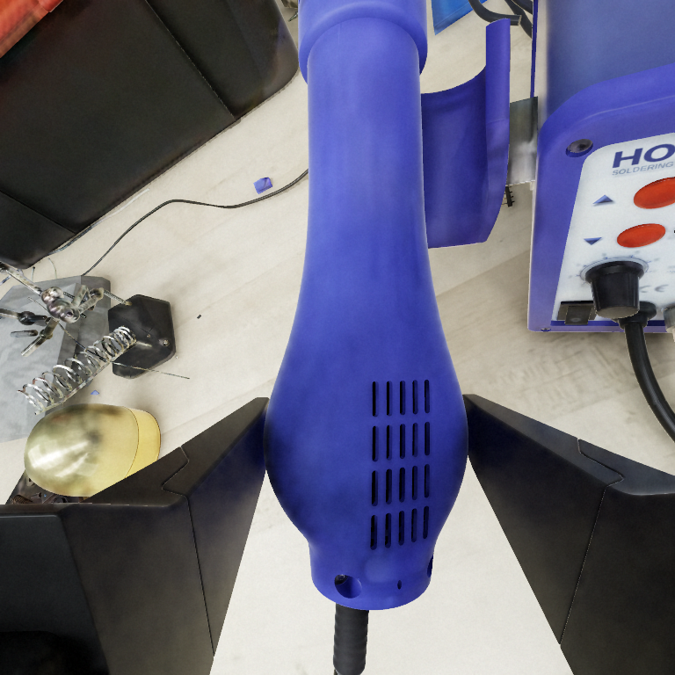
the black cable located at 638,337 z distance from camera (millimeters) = 156
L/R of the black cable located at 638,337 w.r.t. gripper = right
